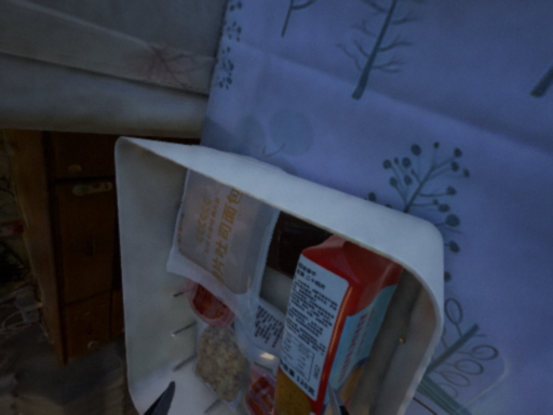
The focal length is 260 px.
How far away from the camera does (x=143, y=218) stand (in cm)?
25.3

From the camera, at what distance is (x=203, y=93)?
0.264 meters

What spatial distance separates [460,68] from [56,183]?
0.837m

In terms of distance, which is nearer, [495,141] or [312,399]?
[495,141]

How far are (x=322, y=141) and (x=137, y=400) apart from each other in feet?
1.213

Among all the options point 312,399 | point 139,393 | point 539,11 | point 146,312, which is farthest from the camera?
point 139,393

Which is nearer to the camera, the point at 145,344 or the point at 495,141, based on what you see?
the point at 495,141

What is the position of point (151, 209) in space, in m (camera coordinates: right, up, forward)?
(-0.125, -0.002, 0.255)

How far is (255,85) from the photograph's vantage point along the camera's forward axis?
0.221 metres

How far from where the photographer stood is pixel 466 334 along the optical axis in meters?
0.150

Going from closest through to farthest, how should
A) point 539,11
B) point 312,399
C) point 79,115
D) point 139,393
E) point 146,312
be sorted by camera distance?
point 539,11 < point 312,399 < point 79,115 < point 146,312 < point 139,393

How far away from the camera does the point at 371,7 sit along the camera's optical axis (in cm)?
15.4

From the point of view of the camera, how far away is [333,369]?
0.139m

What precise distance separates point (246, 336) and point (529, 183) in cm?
22.6

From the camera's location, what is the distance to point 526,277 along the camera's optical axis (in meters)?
0.129

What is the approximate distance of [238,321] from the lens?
9.79 inches

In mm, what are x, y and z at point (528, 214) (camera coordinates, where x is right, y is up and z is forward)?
(123, -3, 124)

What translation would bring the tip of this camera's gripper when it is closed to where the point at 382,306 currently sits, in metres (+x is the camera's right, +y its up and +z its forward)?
(0.078, 0.002, 0.071)

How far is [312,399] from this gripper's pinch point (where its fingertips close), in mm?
79

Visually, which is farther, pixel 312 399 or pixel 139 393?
pixel 139 393

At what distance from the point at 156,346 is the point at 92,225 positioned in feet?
2.026

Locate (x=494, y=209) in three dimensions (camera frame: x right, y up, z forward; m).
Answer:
(0.113, -0.001, 0.132)

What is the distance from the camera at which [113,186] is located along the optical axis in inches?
29.49

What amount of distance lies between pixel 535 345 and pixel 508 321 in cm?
1.4

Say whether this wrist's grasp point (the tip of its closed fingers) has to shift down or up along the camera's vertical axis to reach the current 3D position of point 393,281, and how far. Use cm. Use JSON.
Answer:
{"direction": "up", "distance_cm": 2.0}

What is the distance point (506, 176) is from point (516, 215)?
2.0 cm

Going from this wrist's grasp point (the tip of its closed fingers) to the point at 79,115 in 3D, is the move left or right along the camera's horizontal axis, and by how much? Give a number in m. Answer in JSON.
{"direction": "left", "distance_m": 0.137}
